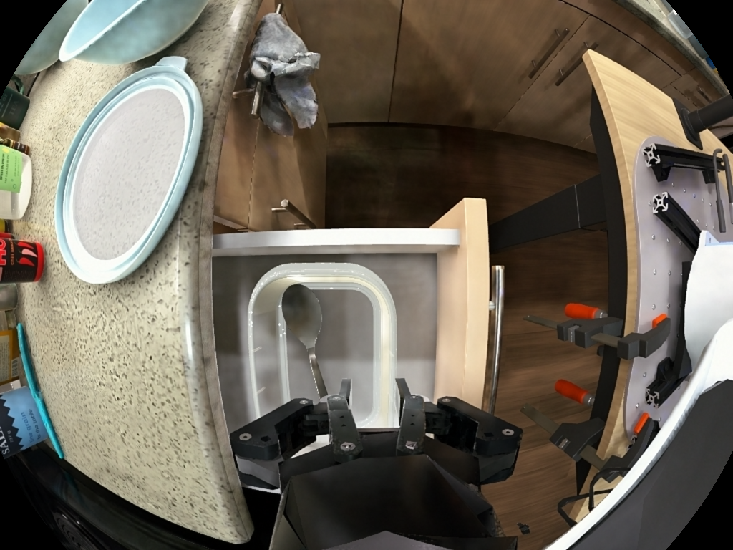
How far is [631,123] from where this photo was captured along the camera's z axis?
8.10 inches

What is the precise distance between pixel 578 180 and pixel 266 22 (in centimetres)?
138.7

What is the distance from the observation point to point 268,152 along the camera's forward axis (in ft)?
1.227

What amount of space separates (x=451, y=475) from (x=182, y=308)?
0.178 meters

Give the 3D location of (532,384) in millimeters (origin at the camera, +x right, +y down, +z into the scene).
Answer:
(725, 479, 1007)

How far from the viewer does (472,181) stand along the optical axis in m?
1.016

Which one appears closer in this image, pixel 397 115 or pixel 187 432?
pixel 187 432

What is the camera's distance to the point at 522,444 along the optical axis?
1005 mm

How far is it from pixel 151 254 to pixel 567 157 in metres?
1.505

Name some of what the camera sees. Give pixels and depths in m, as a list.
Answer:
- spoon (298,316): 0.279 m
- round plastic lid (114,182): 0.154 m
- grey dish towel (278,41): 0.231 m

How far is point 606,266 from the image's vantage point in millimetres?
1008

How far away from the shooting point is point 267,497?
235 mm

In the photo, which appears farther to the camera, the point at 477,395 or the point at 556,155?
the point at 556,155

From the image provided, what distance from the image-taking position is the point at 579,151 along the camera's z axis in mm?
1013

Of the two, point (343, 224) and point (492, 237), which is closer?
point (492, 237)

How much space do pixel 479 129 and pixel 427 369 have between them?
1110 mm

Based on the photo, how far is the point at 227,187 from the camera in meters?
0.264

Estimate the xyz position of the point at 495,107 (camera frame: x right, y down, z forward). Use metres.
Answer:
(0.429, -0.558, 0.746)
